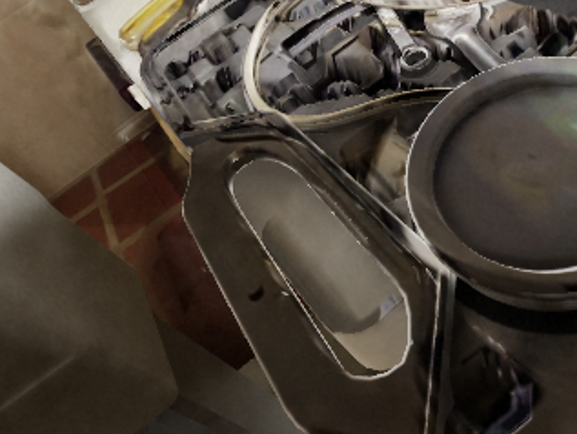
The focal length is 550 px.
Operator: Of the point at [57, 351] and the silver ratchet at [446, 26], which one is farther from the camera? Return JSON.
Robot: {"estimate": "point at [57, 351]"}
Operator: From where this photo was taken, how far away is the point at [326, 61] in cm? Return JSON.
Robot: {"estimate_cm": 33.5}
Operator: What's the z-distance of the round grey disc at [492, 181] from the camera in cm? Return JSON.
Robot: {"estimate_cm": 20.2}
